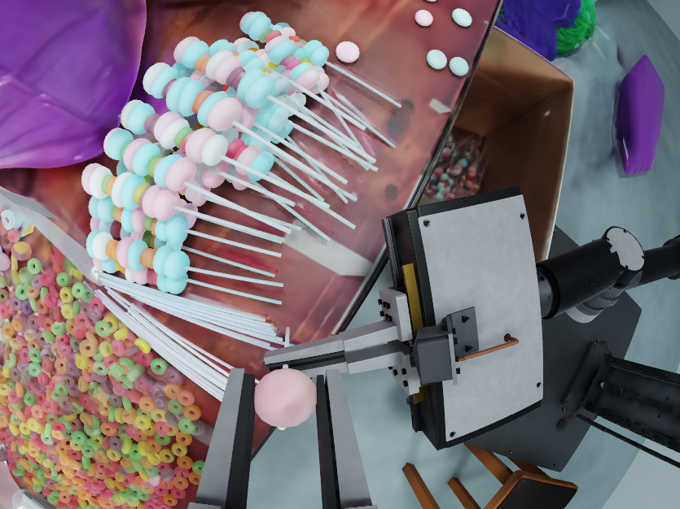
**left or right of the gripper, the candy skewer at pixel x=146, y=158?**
left

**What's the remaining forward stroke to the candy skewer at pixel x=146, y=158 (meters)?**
approximately 0.168 m

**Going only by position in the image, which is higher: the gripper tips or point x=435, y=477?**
the gripper tips

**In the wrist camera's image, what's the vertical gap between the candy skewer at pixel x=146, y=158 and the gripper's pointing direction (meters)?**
up: 0.040 m

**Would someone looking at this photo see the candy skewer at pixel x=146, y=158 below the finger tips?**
no

